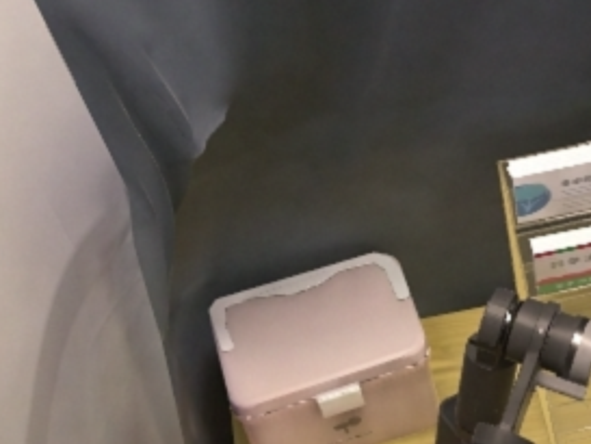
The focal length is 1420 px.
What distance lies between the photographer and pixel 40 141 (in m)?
1.052

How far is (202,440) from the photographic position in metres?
1.694

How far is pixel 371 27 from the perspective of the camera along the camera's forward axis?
133.1 cm

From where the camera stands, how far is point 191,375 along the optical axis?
1.695 metres

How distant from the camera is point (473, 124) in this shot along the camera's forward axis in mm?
1470

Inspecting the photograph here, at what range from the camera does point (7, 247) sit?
3.350 feet

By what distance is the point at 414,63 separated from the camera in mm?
1383

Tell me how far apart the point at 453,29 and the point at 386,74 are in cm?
8.4

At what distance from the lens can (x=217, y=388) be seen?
1770 mm

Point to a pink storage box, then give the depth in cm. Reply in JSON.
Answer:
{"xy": [336, 377], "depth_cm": 150.6}

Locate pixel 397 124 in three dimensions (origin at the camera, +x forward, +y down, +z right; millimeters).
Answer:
(1462, -100, 105)

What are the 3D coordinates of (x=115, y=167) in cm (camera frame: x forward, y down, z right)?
(112.5, -4.1, -13.7)

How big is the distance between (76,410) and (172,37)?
0.318m
